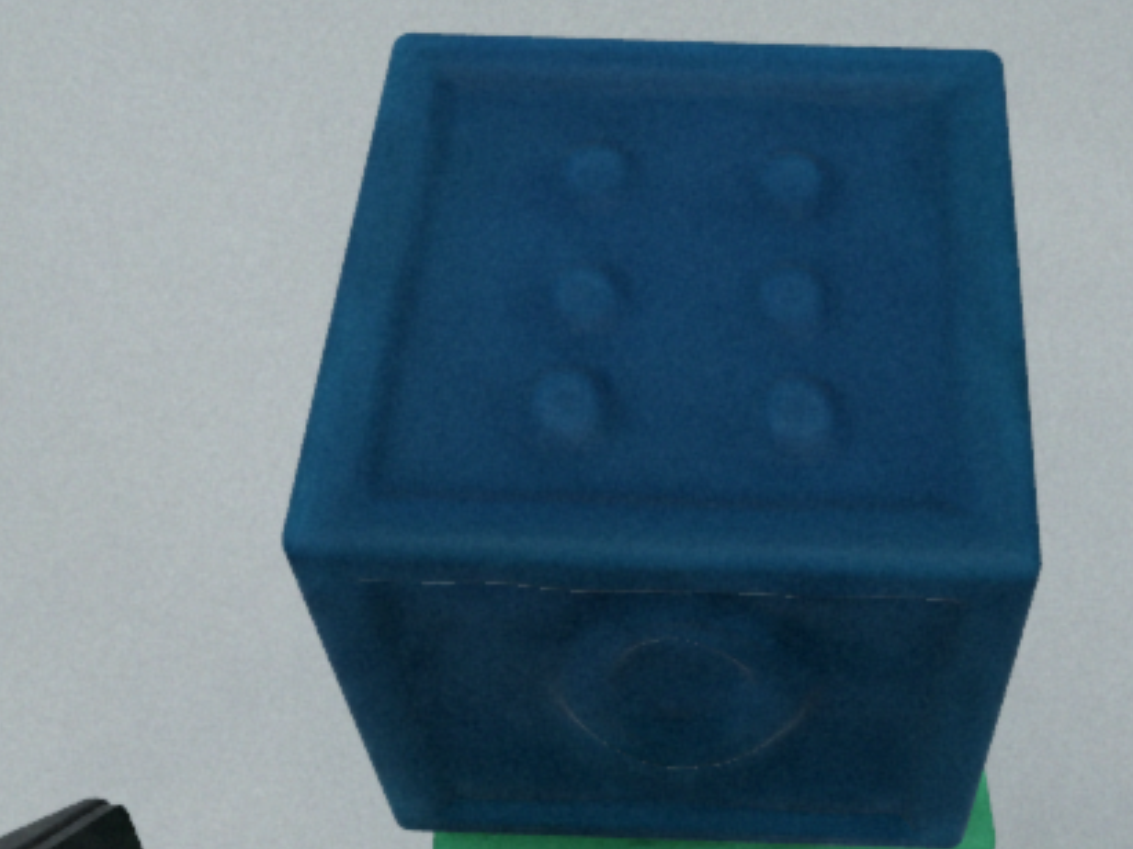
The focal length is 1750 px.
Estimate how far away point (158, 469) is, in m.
0.383
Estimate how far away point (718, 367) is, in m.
0.134
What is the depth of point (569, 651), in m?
0.135
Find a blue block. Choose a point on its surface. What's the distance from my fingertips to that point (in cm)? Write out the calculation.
Where the fingertips would meet: pixel (655, 841), depth ≈ 12.5 cm
Blue block: pixel (594, 282), depth ≈ 13.8 cm
Forward = object depth − fingertip depth = 13.8 − 12.5 = 1.3 cm
Right of the fingertips ≈ -0.5 cm
Down from the fingertips ≈ -4.1 cm
Distance = √(forward² + right² + down²) = √(1.3² + (-0.5)² + (-4.1)²) = 4.3 cm
